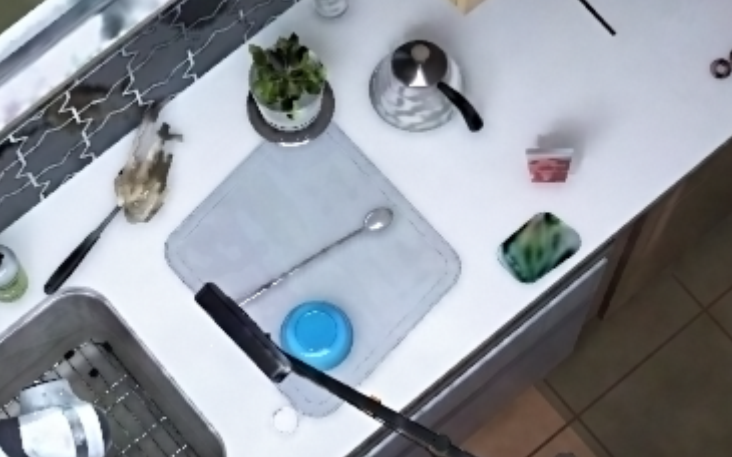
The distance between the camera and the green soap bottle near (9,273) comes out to 310 centimetres.
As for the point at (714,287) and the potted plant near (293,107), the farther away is the point at (714,287).
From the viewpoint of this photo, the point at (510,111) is 330 centimetres away.
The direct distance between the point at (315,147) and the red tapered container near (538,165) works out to 37 centimetres.
